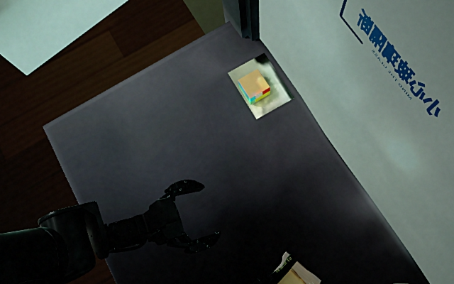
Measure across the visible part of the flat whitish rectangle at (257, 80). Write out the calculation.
Real span ≈ 16.8 cm
Edges: (246, 62), (275, 108)
Apparent span = sqrt((275 - 246)^2 + (108 - 62)^2) = 54 px
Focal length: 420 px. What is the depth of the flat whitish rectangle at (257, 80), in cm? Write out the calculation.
Distance = focal length * real span / apparent span = 420 * 16.8 / 54 = 130.7 cm
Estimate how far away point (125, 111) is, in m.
1.261
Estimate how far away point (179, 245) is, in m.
0.879
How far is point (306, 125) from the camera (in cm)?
119.4
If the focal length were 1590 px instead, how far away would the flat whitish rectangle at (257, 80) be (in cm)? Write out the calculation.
Distance = focal length * real span / apparent span = 1590 * 16.8 / 54 = 494.7 cm
